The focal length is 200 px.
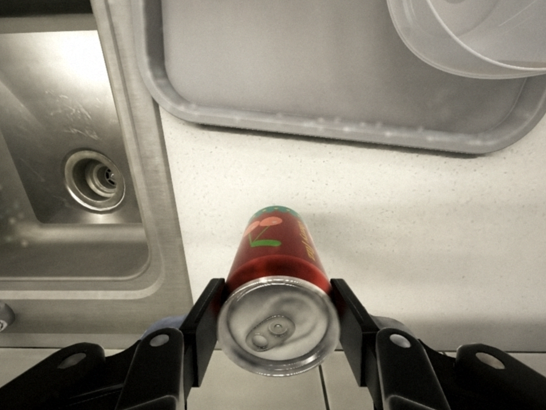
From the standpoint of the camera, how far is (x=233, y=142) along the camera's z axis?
230mm

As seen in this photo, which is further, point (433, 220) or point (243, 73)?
point (433, 220)

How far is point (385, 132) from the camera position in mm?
205

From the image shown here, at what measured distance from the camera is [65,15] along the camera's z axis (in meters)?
0.29

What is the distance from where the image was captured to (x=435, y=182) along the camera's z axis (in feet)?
0.78

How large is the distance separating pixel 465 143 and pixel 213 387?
436 mm

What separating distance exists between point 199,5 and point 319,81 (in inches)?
5.41

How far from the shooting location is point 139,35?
0.18 m

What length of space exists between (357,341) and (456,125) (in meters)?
0.27

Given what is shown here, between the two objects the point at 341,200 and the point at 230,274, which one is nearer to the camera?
the point at 230,274

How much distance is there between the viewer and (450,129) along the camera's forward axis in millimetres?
216

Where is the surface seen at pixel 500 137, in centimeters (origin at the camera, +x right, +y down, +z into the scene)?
(24.0, -7.1, 20.5)

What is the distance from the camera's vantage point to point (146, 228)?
0.888 ft

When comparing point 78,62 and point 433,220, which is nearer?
point 433,220

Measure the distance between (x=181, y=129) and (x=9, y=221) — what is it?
1.479ft

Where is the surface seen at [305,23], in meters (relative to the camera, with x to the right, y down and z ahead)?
(0.032, -0.178, 0.192)

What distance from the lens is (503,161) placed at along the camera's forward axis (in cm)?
22.7
